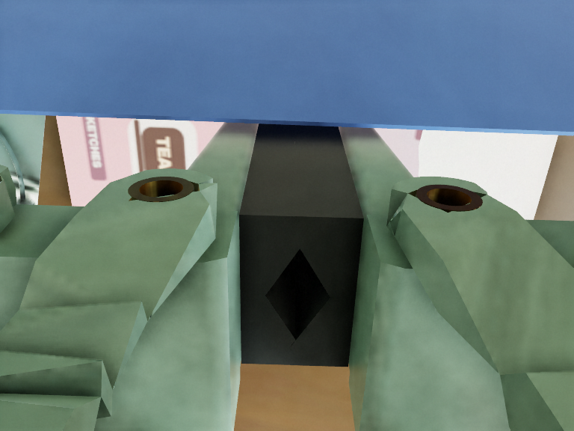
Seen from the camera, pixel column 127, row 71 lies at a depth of 84 mm.
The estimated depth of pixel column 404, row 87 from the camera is 84 mm.
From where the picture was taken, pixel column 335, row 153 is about 76 mm away.
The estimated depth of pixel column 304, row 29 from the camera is 93 mm.
